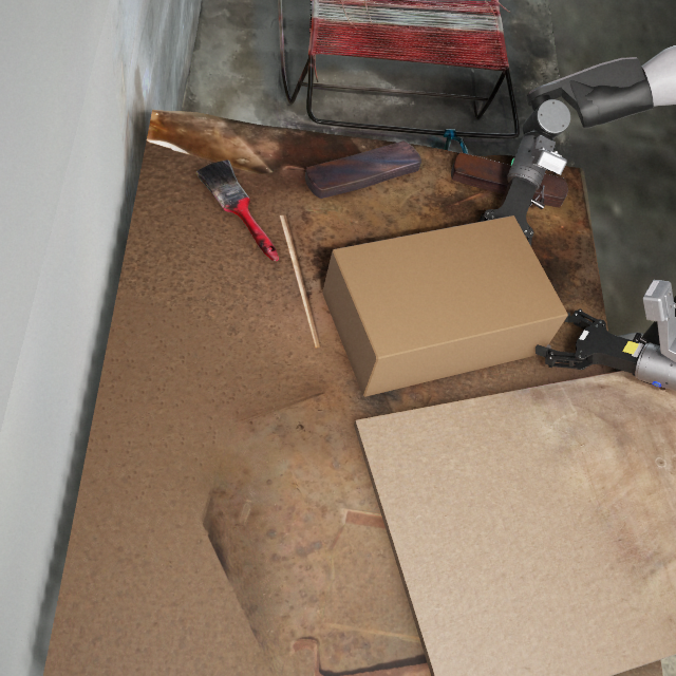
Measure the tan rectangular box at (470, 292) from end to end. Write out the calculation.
Physical size ≈ 32.8 cm
Edge pixels: (335, 326), (545, 275)
Size in the image = √((545 - 335)² + (326 - 275)²) = 216 px
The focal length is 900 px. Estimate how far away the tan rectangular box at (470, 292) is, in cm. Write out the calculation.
Depth = focal length · physical size / size in the image = 900 · 32.8 / 216 = 136.7 cm
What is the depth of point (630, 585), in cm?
122.7
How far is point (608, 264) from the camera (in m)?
2.52
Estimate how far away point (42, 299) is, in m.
1.03
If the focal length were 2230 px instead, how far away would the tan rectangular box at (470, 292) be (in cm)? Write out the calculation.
Depth = focal length · physical size / size in the image = 2230 · 32.8 / 216 = 338.6 cm
